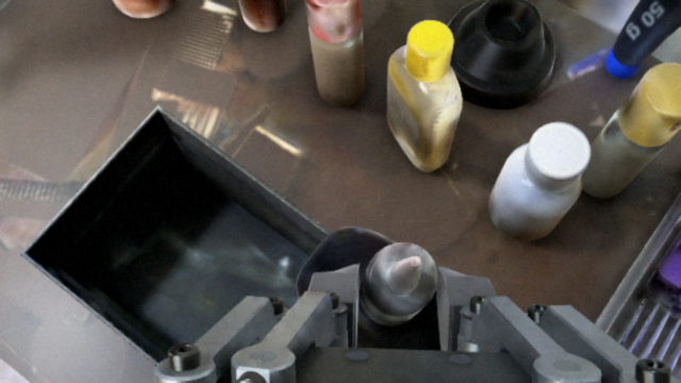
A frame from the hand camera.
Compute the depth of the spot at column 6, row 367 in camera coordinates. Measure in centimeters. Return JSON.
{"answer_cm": 126.1}
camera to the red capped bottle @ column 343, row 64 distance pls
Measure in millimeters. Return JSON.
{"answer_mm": 423}
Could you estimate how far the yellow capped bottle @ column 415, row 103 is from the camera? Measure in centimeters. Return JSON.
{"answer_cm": 38.2}
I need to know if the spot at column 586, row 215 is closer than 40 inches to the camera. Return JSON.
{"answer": true}
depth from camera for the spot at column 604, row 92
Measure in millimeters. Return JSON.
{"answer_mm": 474}
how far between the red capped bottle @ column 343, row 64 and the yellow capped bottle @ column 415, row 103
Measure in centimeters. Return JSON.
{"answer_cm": 6.3}
